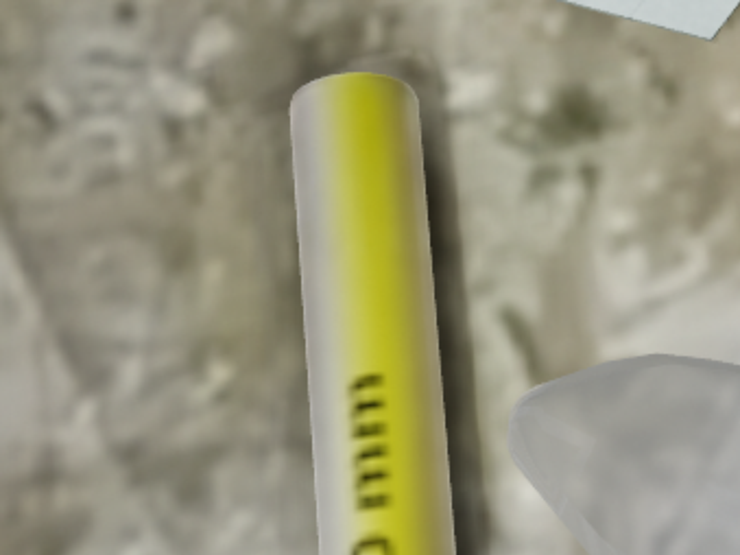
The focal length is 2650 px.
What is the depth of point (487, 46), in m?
0.307
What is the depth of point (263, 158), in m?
0.306
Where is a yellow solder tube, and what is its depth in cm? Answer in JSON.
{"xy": [356, 178], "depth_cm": 28.8}
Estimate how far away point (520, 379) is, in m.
0.295
